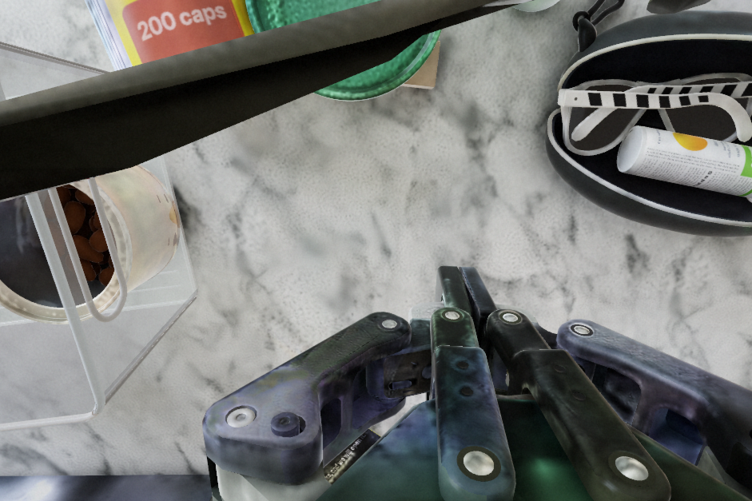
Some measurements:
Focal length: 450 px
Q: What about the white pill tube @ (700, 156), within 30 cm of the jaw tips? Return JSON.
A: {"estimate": true}
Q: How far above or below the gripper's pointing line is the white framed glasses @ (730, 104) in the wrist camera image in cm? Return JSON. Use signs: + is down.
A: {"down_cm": -6.2}
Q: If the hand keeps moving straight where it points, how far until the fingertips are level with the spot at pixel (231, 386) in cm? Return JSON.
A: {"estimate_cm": 11.0}
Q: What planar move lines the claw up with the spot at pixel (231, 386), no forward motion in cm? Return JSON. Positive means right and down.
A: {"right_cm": -13.8, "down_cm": 13.2}
